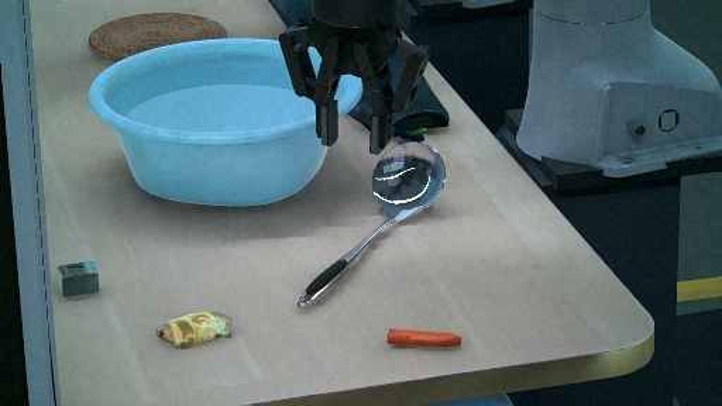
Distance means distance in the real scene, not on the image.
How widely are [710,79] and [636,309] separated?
366mm

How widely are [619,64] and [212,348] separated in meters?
0.529

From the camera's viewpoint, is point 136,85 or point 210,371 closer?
point 210,371

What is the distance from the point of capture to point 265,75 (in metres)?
2.502

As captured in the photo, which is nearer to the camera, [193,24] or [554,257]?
[554,257]

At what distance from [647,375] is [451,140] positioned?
0.305 metres

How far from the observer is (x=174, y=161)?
2.326m

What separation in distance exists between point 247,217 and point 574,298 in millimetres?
341

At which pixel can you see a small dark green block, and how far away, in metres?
[71,274], 2.187 metres

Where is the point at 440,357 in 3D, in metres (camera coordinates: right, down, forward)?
(0.065, 0.127, 2.074)

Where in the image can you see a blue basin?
(234, 105)

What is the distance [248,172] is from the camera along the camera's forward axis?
2.325 m

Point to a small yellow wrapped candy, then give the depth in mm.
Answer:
(175, 331), 2106 mm

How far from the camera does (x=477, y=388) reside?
2056mm

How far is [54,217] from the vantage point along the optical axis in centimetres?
234.7

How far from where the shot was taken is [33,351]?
5.828ft

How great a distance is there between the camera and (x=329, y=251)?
2266 millimetres

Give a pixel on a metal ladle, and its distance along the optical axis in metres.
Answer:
(406,182), 2.353 metres

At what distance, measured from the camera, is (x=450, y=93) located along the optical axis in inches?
102.97

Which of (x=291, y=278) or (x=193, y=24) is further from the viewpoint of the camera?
(x=193, y=24)

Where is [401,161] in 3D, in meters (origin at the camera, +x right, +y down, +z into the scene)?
(0.038, -0.039, 2.357)
